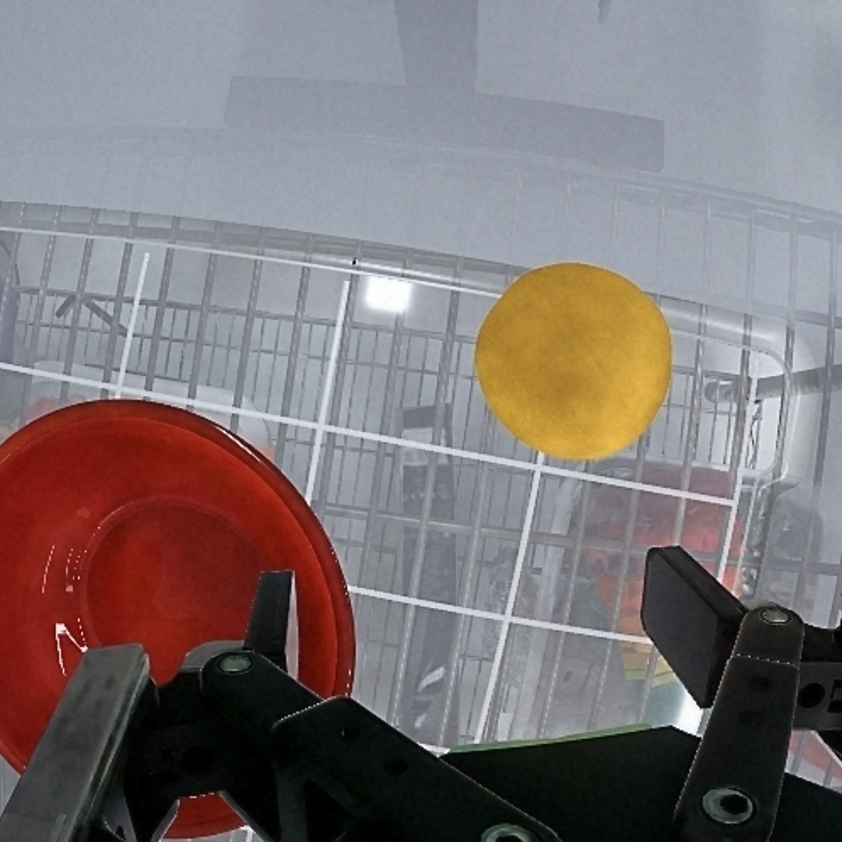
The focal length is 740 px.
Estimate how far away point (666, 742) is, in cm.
8.8
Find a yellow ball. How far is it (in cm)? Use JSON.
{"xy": [544, 358], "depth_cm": 21.6}
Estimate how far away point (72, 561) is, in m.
0.288
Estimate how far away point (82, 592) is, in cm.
29.1
